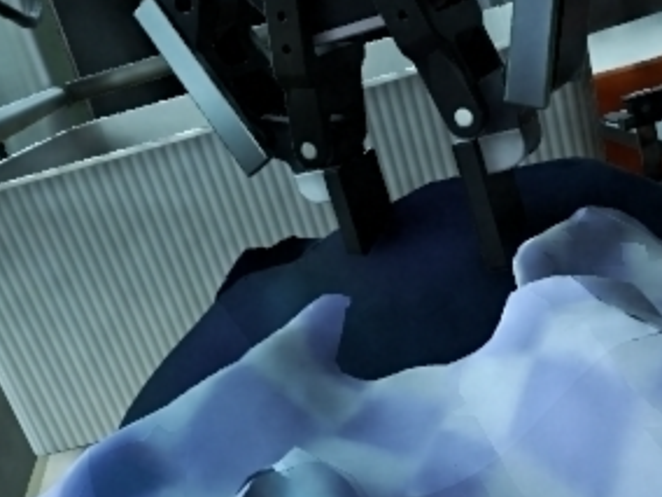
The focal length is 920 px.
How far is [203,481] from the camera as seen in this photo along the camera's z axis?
16.4 cm

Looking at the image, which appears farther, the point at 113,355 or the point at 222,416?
the point at 113,355

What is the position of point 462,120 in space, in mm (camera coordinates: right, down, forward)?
(34, -33, 238)

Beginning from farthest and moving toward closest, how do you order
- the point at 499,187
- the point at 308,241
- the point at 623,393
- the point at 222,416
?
the point at 308,241
the point at 499,187
the point at 222,416
the point at 623,393

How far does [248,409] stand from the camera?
0.569ft

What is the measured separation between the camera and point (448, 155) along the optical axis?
0.477 metres

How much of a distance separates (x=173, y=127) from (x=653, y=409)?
2.180 ft

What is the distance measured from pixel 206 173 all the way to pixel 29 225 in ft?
0.328

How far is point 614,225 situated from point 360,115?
0.086 meters

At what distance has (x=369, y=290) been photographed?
259 millimetres

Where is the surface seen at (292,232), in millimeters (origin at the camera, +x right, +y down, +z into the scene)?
(-20, -9, 496)

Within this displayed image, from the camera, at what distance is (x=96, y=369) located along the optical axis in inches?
20.85

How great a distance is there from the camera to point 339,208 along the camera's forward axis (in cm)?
27.1

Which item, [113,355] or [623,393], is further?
[113,355]

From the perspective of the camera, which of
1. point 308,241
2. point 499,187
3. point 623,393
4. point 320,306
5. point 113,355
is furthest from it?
point 113,355

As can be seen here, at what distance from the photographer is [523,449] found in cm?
14.9

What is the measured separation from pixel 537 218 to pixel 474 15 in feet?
0.200

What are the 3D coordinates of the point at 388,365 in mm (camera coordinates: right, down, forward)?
(15, 31, 244)

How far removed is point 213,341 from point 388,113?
23.3 cm

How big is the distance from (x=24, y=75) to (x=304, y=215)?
1.369 m

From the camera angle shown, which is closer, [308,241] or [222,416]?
[222,416]

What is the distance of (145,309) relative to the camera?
51.6 cm

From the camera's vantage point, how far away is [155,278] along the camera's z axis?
1.673ft
